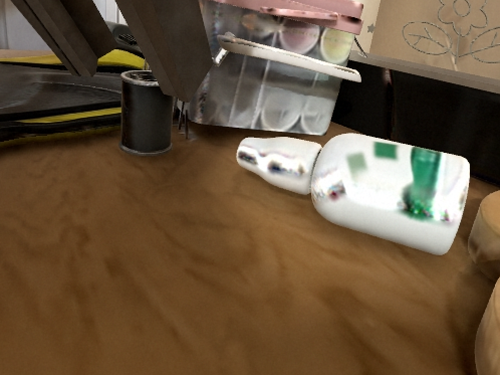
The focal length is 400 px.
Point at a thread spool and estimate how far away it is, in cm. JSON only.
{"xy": [144, 104], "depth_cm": 17.0}
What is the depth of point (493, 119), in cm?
18.4
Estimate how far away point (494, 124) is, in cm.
18.4
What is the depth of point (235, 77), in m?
0.19
